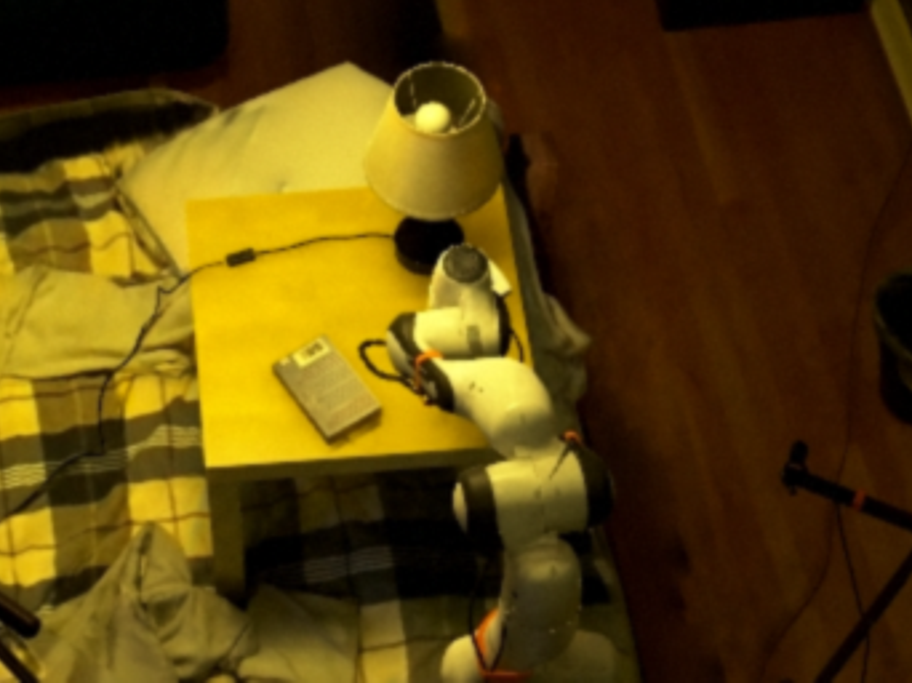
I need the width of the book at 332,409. approximately 0.4 ft
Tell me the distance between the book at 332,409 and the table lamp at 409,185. approximately 1.3 ft
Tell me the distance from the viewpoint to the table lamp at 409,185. approximately 13.9 ft
